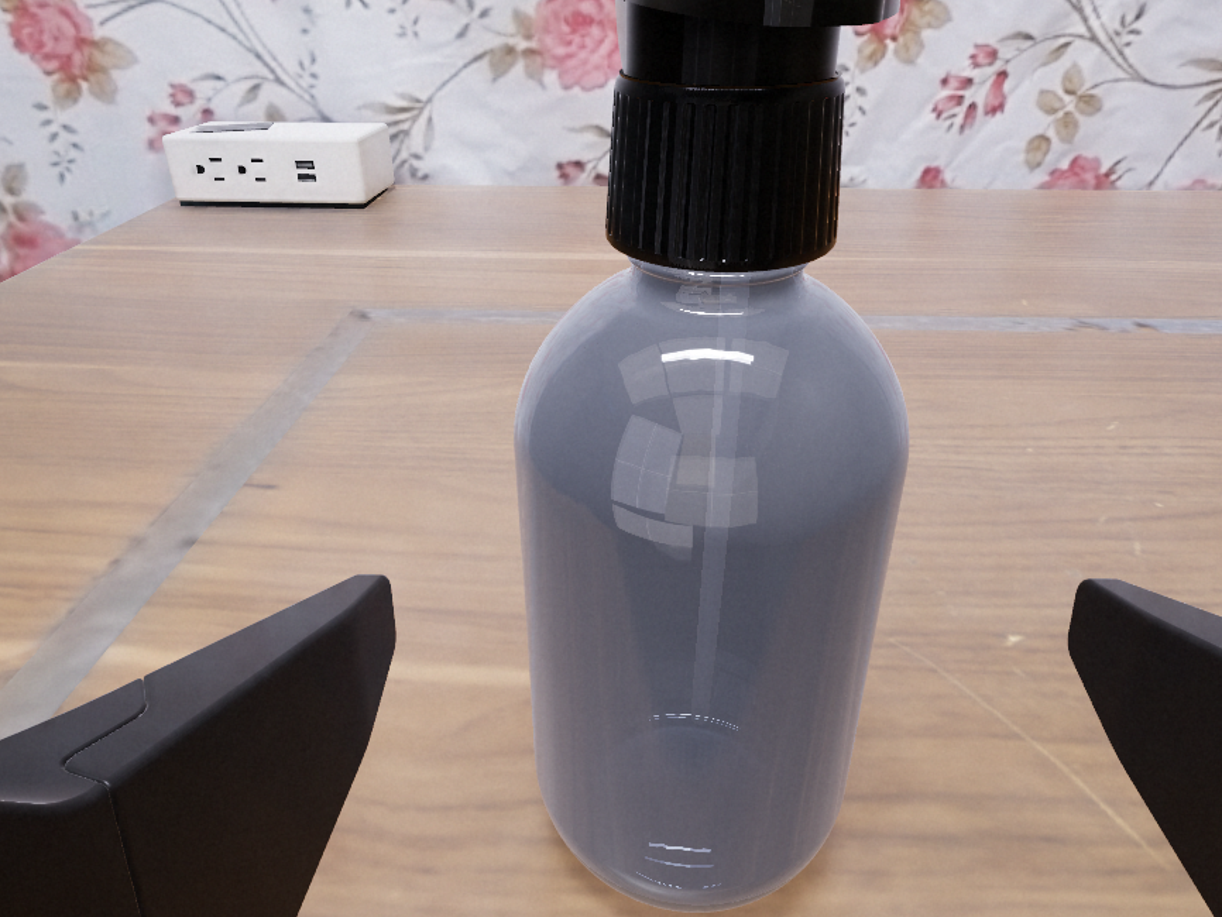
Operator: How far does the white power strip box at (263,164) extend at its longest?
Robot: Roughly 6.0 in.
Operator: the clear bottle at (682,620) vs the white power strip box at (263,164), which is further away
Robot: The white power strip box is the farther one.
